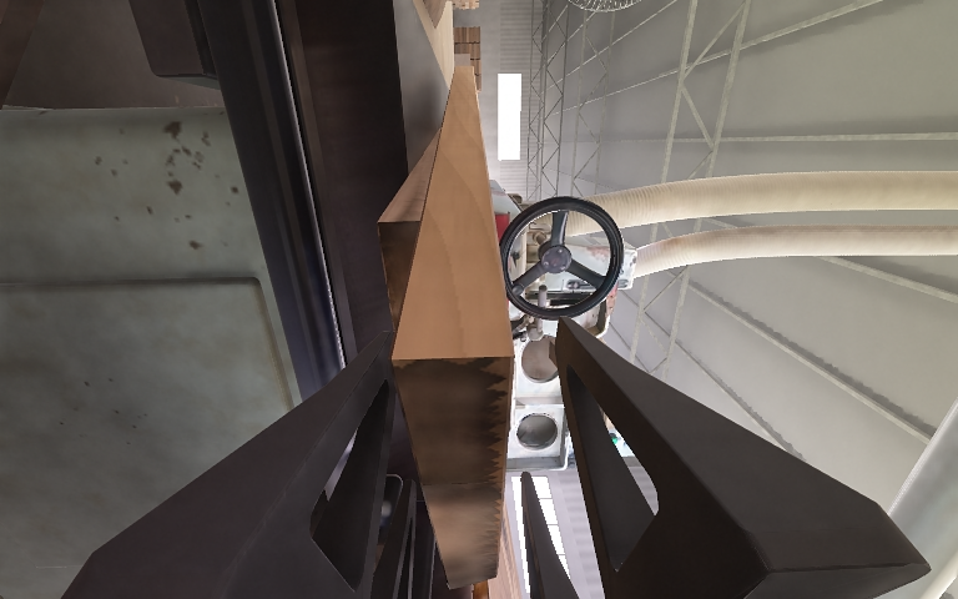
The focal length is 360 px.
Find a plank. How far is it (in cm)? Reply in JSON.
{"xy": [454, 235], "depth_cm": 9.6}
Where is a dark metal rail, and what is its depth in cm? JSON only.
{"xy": [301, 288], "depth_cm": 19.3}
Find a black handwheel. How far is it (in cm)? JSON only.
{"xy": [556, 251], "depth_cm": 64.2}
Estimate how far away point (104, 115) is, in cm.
34.6
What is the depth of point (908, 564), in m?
0.038
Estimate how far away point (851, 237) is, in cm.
118.3
